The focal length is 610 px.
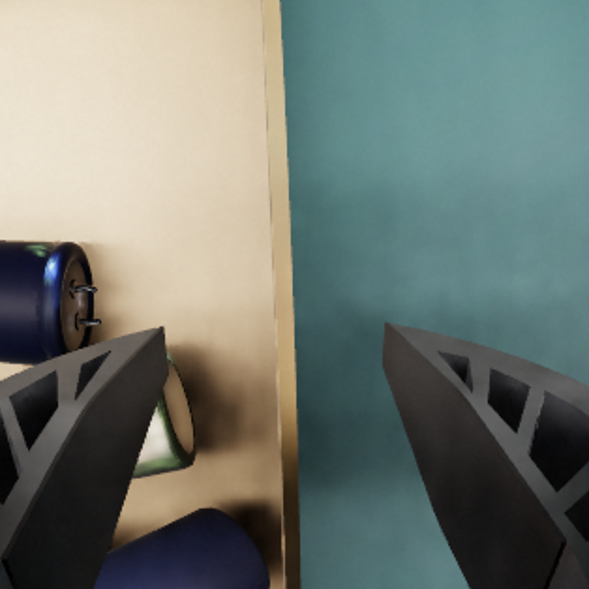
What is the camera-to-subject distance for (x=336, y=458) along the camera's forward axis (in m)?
0.192

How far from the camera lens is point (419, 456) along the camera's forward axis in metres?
0.103

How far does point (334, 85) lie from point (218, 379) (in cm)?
9.8

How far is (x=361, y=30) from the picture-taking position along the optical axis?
0.179 meters

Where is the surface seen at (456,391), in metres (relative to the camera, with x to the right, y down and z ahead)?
(0.023, 0.014, 0.085)

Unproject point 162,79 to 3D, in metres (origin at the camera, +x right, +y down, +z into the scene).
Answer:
(-0.040, -0.064, 0.171)

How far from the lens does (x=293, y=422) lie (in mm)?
102

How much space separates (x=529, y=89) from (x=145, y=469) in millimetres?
166

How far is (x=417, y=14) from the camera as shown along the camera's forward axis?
0.180 meters

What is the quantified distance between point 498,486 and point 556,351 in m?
0.135

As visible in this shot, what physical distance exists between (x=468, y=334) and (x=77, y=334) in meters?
0.119

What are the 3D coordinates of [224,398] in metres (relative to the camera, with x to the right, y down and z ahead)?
(-0.021, 0.032, 0.183)

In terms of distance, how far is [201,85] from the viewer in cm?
17.2

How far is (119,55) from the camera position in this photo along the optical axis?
17.0cm

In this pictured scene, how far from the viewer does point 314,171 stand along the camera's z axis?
7.21 inches

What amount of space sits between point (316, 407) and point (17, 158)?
4.80 inches

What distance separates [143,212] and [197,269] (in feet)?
0.077

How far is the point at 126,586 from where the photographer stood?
140 millimetres
